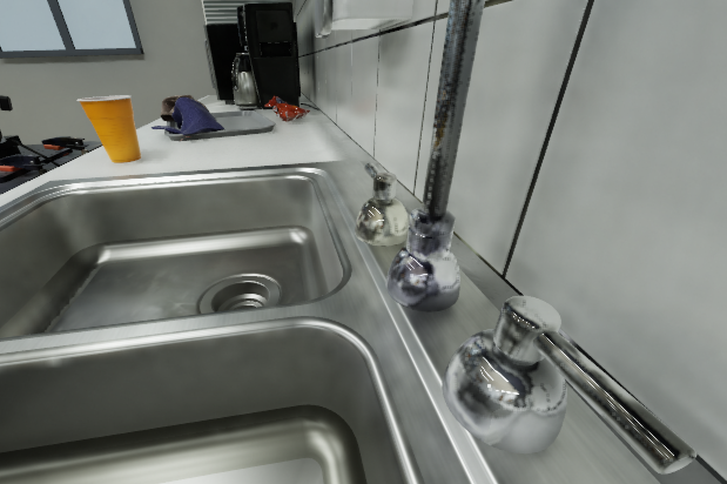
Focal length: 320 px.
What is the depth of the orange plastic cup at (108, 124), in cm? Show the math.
True size ≈ 13.8 cm
Edges: (104, 96), (115, 163)
Size in pixels = √((115 - 104)² + (163 - 96)²) = 68 px
Depth = focal length × true size / size in pixels = 320 × 13.8 / 68 = 64.9 cm
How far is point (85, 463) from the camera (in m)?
0.265
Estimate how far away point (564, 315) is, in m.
0.214
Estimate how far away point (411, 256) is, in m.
0.235
